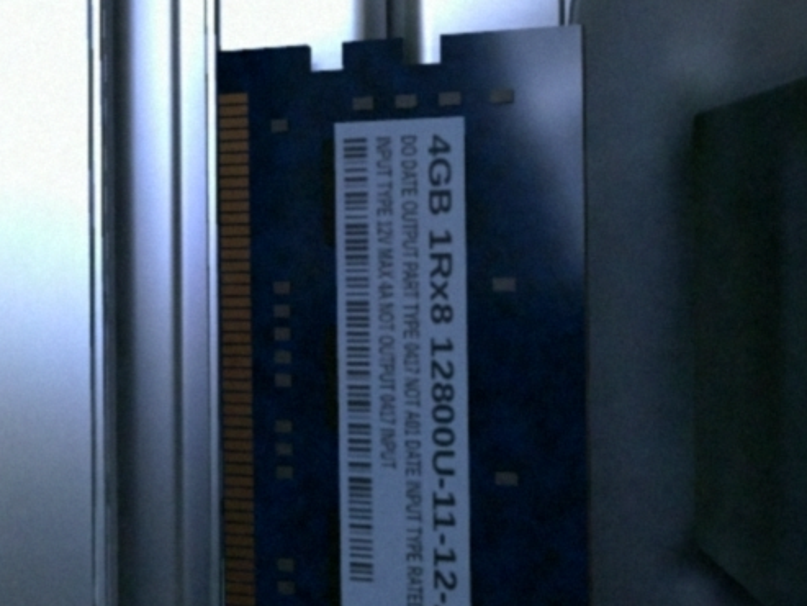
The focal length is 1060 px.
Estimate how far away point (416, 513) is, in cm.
8.4
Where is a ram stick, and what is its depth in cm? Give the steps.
Pixel: (370, 411)
Edges: (221, 343), (589, 338)
Size in the image = √((589 - 221)² + (343 - 338)²) = 368 px
Physical size ≈ 3.0 cm
Depth = focal length × physical size / size in the image = 1060 × 3.0 / 368 = 8.6 cm
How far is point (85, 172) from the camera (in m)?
0.09
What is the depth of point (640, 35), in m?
0.08
